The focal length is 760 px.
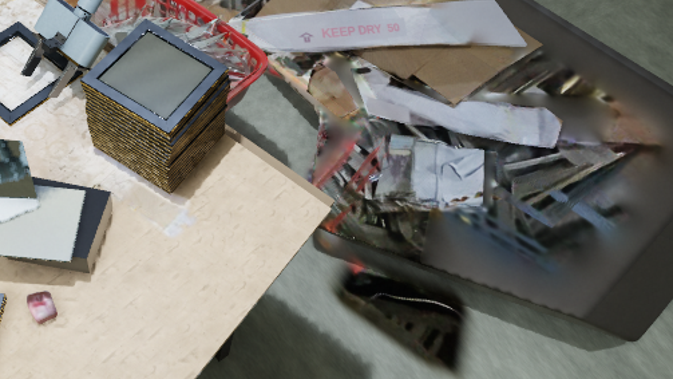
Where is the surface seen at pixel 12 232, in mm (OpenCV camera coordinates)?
(-631, 84, 1501)

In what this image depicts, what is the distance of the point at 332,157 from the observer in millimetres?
2723

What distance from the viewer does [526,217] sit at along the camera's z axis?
8.964ft

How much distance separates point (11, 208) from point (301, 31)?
1.670 metres

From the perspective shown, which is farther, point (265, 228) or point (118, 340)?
point (265, 228)

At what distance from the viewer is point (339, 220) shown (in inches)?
102.57

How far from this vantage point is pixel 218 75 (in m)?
1.590

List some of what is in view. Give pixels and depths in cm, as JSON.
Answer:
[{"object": "long white packaging", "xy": [383, 22], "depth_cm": 298.4}, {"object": "square mirror", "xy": [14, 176], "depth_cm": 153.3}]

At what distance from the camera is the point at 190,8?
226.3cm

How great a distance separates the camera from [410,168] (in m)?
2.753

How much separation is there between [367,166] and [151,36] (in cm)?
125.0

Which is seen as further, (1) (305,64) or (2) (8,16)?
(1) (305,64)

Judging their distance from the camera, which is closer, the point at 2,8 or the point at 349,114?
the point at 2,8

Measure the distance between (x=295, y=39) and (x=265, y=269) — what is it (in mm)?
1508

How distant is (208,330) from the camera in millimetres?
1561

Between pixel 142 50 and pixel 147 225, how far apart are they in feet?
1.219

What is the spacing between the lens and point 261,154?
1817mm

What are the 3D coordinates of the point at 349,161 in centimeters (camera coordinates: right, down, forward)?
(4.9, -10.1, 272.8)
